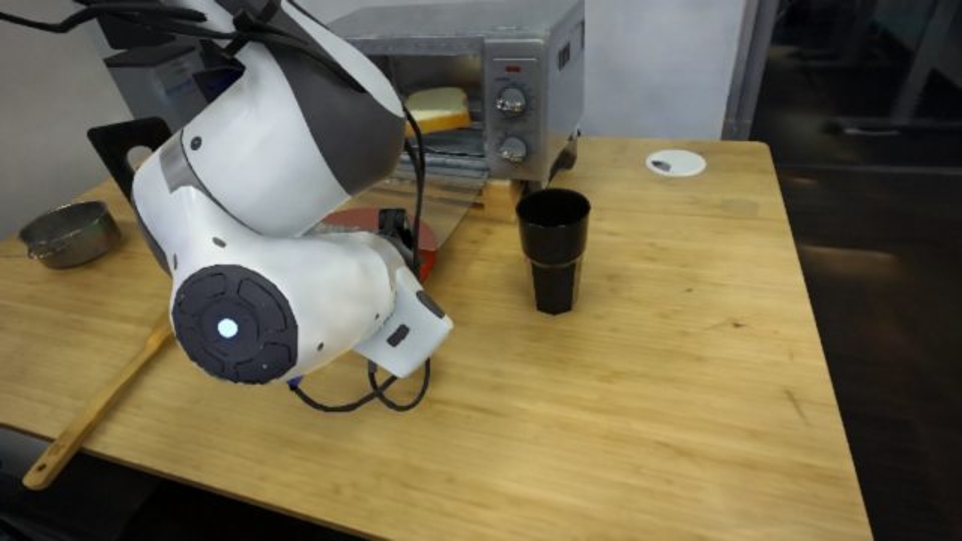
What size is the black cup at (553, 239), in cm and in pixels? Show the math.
Actual size ≈ 14.2 cm
Edges: (553, 188), (553, 315)
Size in pixels = 315 - 188 = 127 px
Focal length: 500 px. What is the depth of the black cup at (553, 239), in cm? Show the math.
Depth = focal length * actual size / size in pixels = 500 * 14.2 / 127 = 55.9 cm
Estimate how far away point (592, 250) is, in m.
0.660
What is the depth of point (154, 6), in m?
0.237
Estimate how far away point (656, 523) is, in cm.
38.7
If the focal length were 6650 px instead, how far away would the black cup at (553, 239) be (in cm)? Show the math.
Depth = focal length * actual size / size in pixels = 6650 * 14.2 / 127 = 743.5 cm
